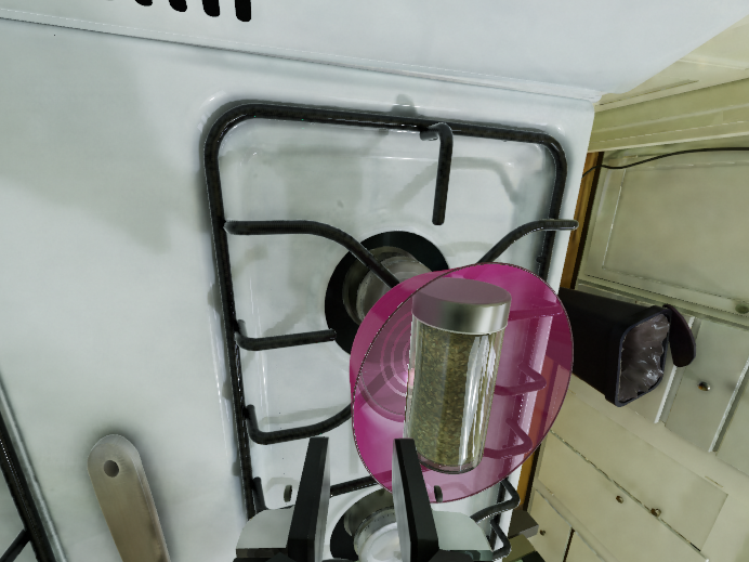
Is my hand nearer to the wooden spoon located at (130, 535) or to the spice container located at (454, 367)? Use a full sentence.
Of the wooden spoon located at (130, 535) and the spice container located at (454, 367), the one closer to the gripper's fingertips is the spice container.
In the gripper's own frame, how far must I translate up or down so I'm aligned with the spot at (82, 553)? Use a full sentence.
The gripper's vertical error to the spot at (82, 553), expressed in its own frame, is 0.115 m down.
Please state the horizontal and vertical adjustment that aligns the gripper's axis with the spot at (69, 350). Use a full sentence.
Aligning the claw with the spot at (69, 350) in the gripper frame takes 0.145 m to the left and 0.017 m up.
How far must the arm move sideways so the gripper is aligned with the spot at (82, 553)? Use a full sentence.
The horizontal offset in the image from the tool tip to the spot at (82, 553) is 0.167 m to the left.
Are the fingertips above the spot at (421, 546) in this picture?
Yes.
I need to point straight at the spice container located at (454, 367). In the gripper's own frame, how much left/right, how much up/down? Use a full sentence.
To center the spice container located at (454, 367) on the tool axis, the gripper moves 0.041 m to the right and 0.018 m up.
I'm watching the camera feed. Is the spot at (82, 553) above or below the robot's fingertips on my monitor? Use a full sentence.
The spot at (82, 553) appears below the robot's fingertips in the photo.
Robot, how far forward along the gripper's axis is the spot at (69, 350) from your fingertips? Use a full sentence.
Measured along the approach axis, the fingertips are short of the spot at (69, 350) by 0.051 m.
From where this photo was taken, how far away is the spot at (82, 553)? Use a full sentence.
Relative to the camera, the spot at (82, 553) sits at a depth of 0.189 m.
